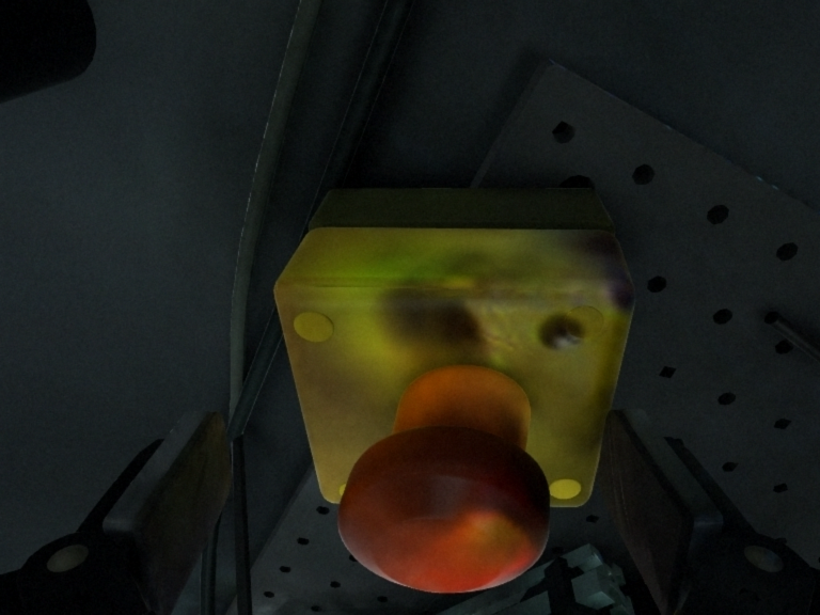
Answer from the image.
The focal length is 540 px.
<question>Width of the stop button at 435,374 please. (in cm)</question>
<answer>7.1 cm</answer>
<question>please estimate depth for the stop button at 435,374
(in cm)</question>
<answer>11.4 cm</answer>
